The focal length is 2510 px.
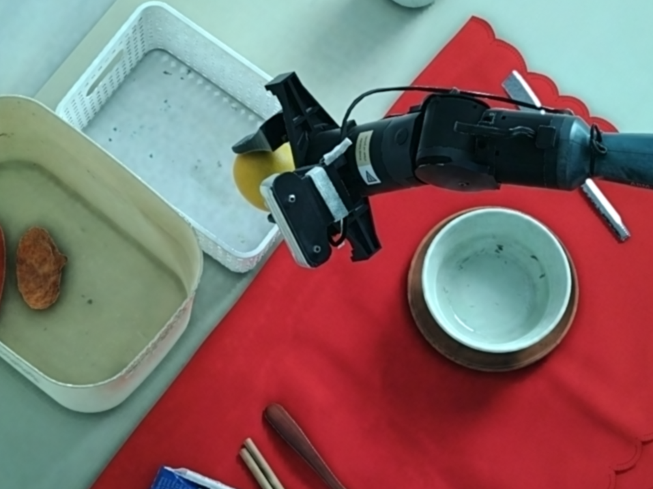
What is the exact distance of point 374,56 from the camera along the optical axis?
7.454ft

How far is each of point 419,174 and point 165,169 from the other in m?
0.388

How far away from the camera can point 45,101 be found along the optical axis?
224.4cm

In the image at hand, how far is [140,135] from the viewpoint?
223.6 centimetres

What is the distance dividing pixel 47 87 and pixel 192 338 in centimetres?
26.5

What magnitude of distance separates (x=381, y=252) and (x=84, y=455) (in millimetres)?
315

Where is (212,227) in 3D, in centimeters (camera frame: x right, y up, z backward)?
(-10.0, 1.5, -221.4)

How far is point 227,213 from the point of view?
221.8 cm

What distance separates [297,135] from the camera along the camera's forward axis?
200.1 centimetres

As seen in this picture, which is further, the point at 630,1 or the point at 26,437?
the point at 630,1

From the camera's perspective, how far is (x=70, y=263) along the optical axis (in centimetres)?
219.8

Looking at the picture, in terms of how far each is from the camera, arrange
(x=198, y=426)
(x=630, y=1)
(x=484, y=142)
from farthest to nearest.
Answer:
(x=630, y=1) → (x=198, y=426) → (x=484, y=142)

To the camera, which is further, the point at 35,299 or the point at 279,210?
the point at 35,299

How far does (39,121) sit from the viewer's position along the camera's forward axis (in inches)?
83.59

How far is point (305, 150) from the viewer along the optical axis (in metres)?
1.999

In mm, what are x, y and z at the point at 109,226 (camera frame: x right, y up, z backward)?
(-190, 16, -2209)

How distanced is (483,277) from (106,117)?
0.364 metres
